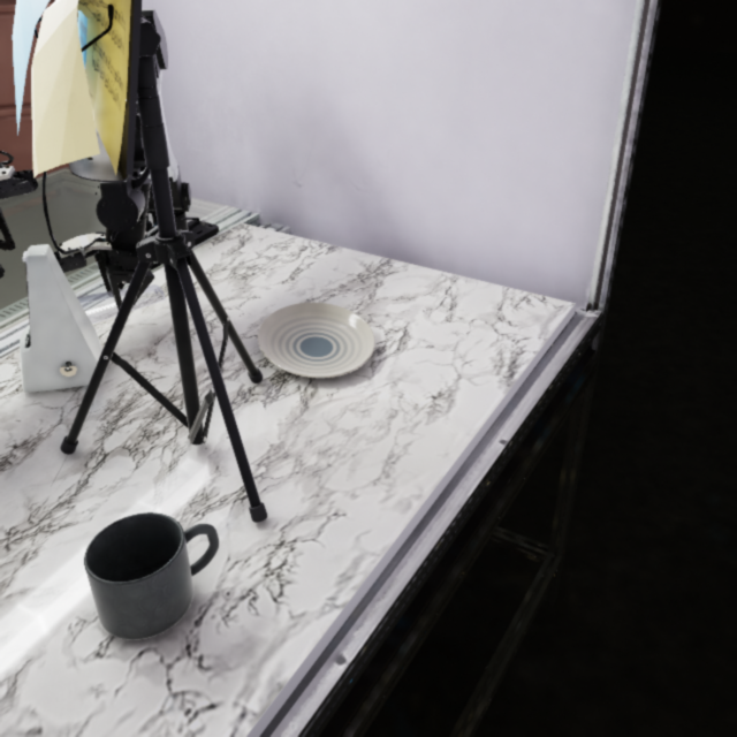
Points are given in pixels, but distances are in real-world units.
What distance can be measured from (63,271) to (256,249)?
0.450 metres

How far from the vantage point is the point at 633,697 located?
5.325 feet

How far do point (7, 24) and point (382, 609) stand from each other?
6.534 ft

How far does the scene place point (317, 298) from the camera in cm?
141.2

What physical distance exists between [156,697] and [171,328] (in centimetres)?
68.8

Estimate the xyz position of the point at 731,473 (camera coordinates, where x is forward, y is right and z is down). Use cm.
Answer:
(219.3, 96.9, 28.1)

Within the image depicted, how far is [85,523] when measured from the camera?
3.117 ft

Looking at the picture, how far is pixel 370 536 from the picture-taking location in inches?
36.72

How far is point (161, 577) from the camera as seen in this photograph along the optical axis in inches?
30.58

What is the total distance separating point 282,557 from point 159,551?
132mm

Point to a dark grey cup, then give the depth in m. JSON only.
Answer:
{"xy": [120, 568], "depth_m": 0.859}

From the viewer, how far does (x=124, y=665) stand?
0.788 m

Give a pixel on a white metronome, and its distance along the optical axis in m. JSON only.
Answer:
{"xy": [57, 311], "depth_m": 1.130}

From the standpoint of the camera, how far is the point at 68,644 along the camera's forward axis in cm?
80.8

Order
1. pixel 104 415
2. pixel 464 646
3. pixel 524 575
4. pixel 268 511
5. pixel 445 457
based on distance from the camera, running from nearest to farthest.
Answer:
pixel 268 511
pixel 445 457
pixel 104 415
pixel 464 646
pixel 524 575

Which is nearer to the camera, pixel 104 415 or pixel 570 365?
pixel 104 415

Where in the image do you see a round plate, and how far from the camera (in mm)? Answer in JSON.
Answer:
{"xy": [326, 341], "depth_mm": 1280}

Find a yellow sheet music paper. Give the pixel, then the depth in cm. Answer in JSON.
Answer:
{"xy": [93, 105], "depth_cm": 78.2}

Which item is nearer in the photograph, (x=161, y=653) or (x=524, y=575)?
(x=161, y=653)

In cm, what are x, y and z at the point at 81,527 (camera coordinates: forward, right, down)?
(94.4, -33.0, 18.3)

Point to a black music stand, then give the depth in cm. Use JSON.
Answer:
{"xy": [139, 67], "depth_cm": 79.9}

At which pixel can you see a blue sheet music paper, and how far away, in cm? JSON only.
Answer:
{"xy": [25, 19], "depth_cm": 81.2}

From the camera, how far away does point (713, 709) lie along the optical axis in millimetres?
1600
